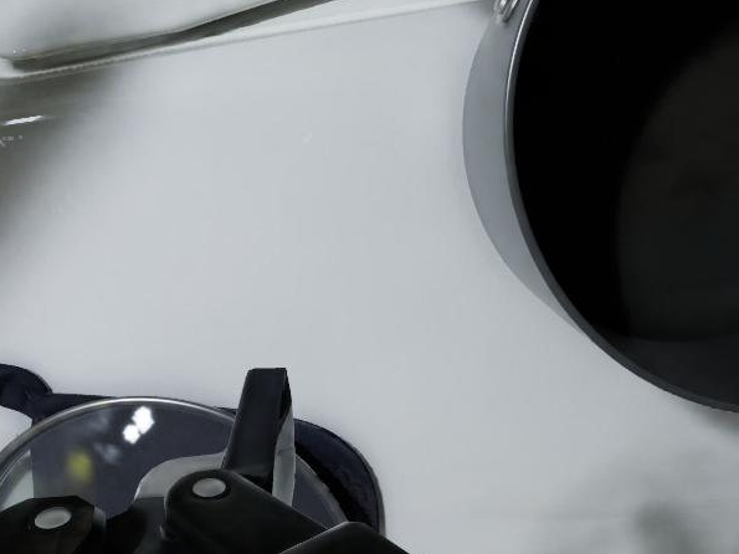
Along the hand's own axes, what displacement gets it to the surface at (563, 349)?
The TCP reaches the surface at (563, 349) after a tool-frame translation of 0.063 meters to the right, 0.086 meters down and 0.222 meters forward.
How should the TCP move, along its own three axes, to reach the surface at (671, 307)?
The gripper should go 0.107 meters to the right, 0.063 meters down and 0.216 meters forward.
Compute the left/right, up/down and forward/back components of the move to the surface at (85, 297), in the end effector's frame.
The TCP reaches the surface at (85, 297) after a tool-frame translation of 0.152 meters to the left, 0.062 meters down and 0.221 meters forward.
